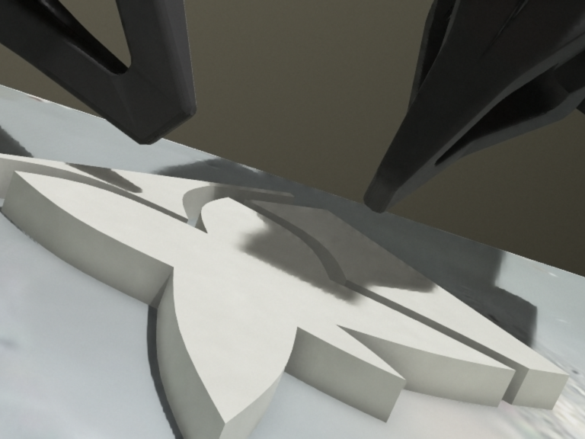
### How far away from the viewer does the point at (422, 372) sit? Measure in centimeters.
19.1 centimetres

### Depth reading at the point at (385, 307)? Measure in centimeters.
20.6 centimetres

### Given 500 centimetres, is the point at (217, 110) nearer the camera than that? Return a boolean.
True

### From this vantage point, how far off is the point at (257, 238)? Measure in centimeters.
21.6 centimetres

